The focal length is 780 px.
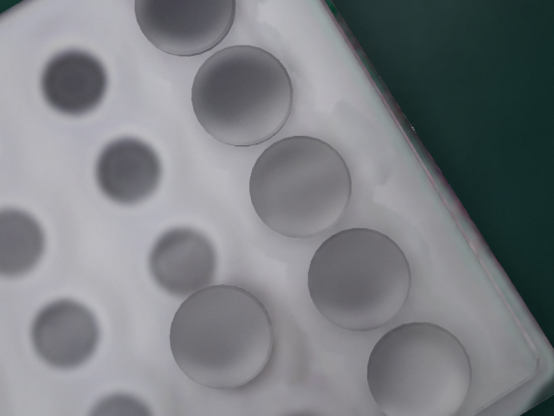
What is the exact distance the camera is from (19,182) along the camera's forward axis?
0.506 feet

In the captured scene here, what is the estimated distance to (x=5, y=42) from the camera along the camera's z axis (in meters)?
0.156

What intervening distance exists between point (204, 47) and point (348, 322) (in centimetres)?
6.0

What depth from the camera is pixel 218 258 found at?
15.3cm

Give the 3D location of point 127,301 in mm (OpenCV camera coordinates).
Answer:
(-29, 18, 153)

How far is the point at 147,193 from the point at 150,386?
3.8 cm

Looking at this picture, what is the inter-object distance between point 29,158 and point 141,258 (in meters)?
0.030

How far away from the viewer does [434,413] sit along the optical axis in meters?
0.148

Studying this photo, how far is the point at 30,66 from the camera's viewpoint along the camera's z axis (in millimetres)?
155

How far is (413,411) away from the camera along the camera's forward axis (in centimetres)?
14.9

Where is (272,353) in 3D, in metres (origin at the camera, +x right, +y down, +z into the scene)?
(-0.001, 0.028, 0.152)

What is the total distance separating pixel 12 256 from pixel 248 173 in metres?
0.049

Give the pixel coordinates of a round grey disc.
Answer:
(257,82)

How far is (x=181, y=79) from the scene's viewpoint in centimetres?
15.5

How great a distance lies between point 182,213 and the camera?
0.504 ft
